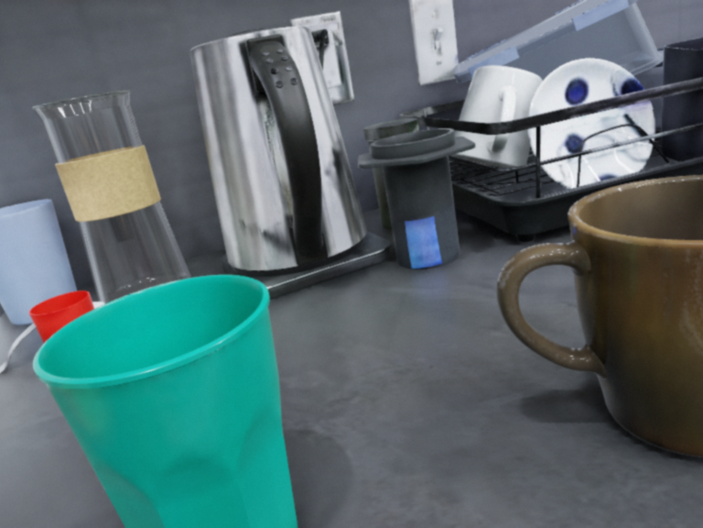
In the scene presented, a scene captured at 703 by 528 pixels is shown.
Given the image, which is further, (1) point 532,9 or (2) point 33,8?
(1) point 532,9

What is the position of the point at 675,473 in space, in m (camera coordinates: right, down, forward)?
(0.140, 0.090, 0.226)

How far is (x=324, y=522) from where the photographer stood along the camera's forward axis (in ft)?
0.772

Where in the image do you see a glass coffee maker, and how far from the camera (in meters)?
(144,234), 0.526 meters

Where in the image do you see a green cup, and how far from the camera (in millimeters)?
(148, 420), 169 millimeters

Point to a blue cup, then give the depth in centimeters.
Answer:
[5,247], 52.8 centimeters

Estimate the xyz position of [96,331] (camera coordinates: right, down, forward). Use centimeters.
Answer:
(-10.9, 2.9, 22.3)

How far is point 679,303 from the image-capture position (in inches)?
7.69

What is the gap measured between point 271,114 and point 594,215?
30.8 cm

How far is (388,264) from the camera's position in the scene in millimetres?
536

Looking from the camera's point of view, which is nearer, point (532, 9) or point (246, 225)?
point (246, 225)

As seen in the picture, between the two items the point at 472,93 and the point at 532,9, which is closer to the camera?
the point at 472,93

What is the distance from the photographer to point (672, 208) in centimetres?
26.6

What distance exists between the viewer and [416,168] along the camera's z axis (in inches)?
18.54

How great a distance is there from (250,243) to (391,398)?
253 millimetres

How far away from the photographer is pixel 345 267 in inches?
20.65

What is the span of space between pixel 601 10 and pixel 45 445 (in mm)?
660

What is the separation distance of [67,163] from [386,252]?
32.1 cm

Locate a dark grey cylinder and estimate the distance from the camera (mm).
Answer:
(410, 217), 490 mm

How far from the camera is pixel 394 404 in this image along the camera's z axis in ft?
1.013

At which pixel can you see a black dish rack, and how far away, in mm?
(629, 99), 470 mm

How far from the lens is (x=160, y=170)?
0.657 metres

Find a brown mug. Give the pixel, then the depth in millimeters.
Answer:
(683, 342), 200 millimeters
